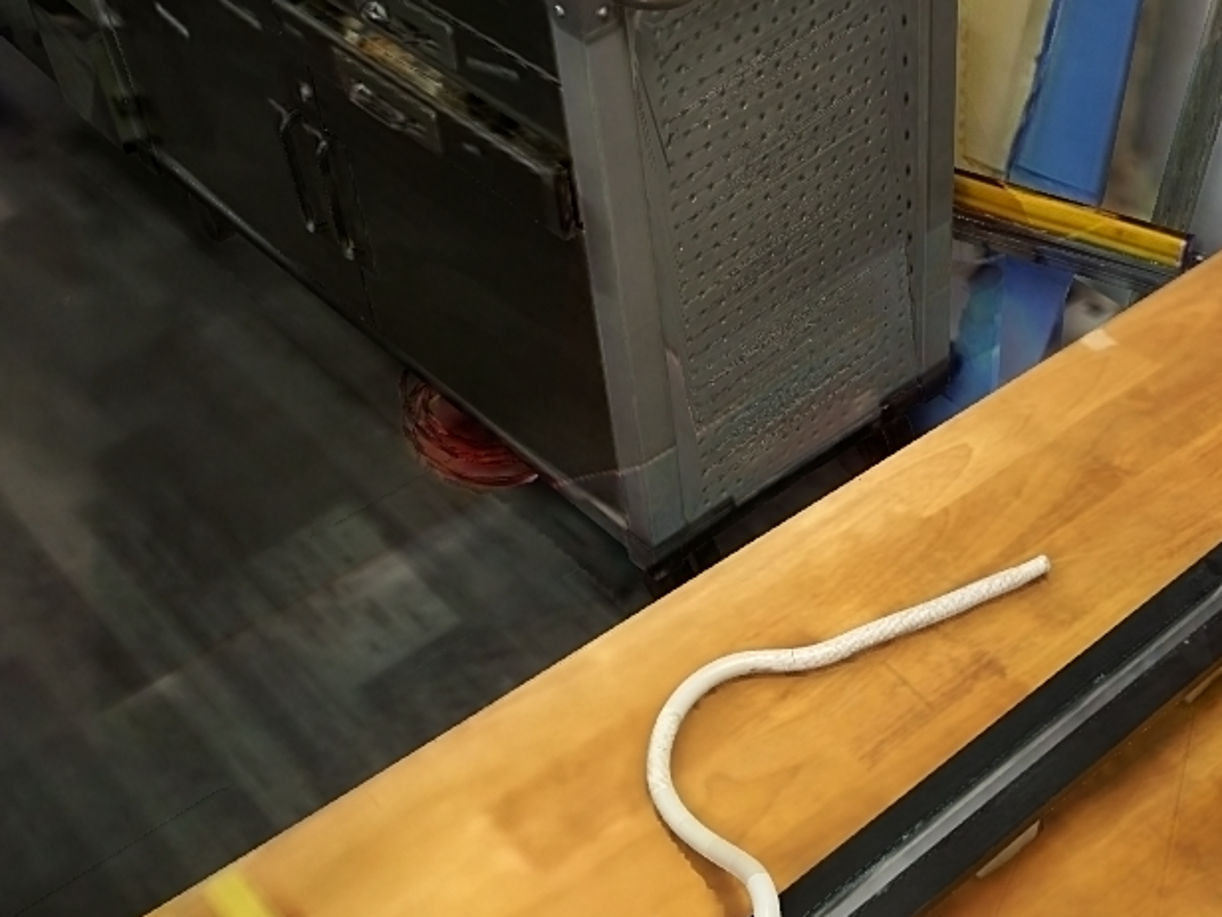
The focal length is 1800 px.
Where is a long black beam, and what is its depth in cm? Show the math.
Location: (1157, 640)
Edges: (989, 726), (1054, 807)
Size in pixels = √((1054 - 989)² + (807 - 726)²) = 104 px
Physical size ≈ 6.9 cm
Depth = focal length · physical size / size in pixels = 1800 · 6.9 / 104 = 119.4 cm
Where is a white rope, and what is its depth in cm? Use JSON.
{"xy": [734, 665], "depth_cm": 128.0}
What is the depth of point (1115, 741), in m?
1.164
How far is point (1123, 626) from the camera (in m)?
1.231
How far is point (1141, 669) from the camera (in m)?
1.216
